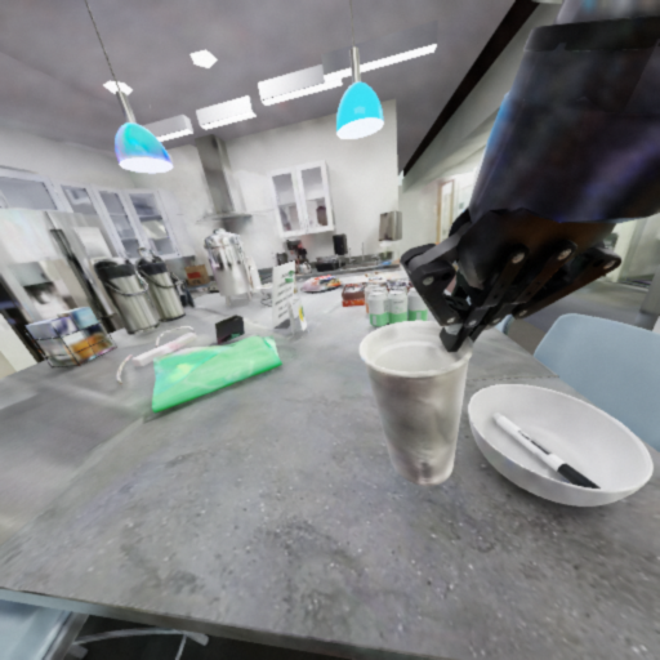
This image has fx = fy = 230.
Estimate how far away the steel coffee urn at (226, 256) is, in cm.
134.9
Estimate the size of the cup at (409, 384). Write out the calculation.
True span ≈ 15.5 cm
Opposite edges: (395, 469), (421, 321)
Span in the image = √((421 - 395)² + (469 - 321)²) = 150 px
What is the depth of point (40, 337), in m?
0.86
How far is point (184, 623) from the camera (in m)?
0.24
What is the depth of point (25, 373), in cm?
91.4
